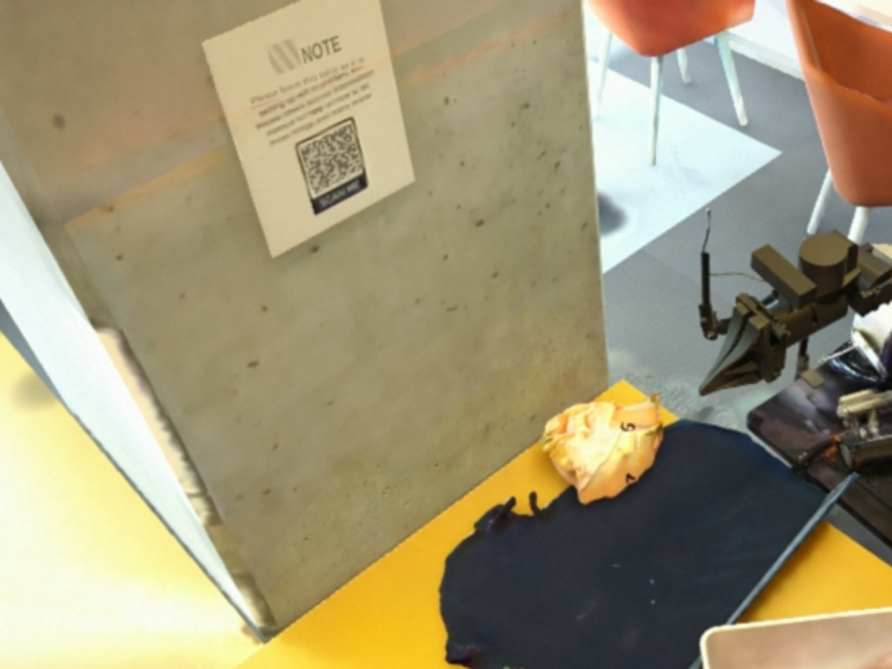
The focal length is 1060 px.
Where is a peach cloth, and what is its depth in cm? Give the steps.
Position in the image: (614, 443)
Edges: (551, 459), (660, 442)
Size in pixels = √((660 − 551)² + (459 − 442)²) = 110 px
Real size ≈ 18.8 cm
Depth = focal length × real size ÷ size in pixels = 1060 × 18.8 ÷ 110 = 181.2 cm
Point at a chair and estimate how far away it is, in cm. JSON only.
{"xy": [853, 70], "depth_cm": 293.7}
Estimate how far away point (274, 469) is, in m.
1.466
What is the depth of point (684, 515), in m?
1.743
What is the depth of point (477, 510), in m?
1.789
